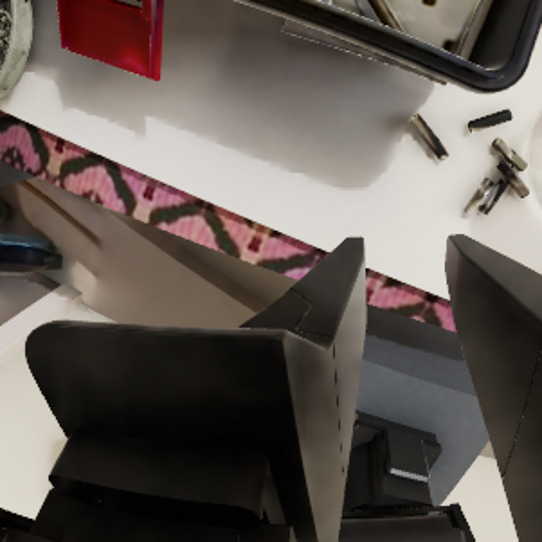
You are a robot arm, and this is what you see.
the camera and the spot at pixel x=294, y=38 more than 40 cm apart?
No.
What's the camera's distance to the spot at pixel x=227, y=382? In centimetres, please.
Roughly 4.1 cm.
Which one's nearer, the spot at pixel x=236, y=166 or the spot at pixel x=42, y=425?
The spot at pixel x=236, y=166.
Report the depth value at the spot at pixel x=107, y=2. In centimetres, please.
Roughly 16.0 cm.
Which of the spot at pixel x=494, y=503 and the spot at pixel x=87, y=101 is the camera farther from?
The spot at pixel x=494, y=503.
